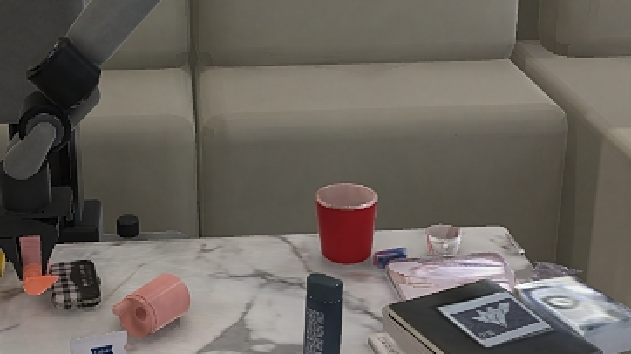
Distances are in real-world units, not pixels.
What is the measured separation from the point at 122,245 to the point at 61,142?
30.7cm

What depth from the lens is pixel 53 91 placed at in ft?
3.95

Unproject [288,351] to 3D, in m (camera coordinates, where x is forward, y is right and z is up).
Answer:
(1.259, -0.030, -0.193)

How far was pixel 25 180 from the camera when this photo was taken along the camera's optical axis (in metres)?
1.24

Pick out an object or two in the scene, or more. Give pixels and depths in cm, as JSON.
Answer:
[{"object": "black notebook", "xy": [454, 328], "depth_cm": 119.8}, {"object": "red tall cup", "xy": [349, 234], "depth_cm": 143.9}]

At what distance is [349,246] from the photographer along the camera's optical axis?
144.7 cm

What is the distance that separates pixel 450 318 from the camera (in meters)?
1.22

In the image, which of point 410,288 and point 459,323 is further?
point 410,288

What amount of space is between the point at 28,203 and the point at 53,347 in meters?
0.16

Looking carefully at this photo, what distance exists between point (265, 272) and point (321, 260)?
80 millimetres

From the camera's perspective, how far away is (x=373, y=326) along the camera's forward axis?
131.4 centimetres

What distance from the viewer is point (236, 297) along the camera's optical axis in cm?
137.7

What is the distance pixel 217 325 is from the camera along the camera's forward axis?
1311mm

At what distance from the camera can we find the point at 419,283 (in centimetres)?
139.8

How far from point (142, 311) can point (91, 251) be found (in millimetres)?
244

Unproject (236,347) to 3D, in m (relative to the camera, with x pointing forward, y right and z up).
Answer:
(1.264, -0.088, -0.190)
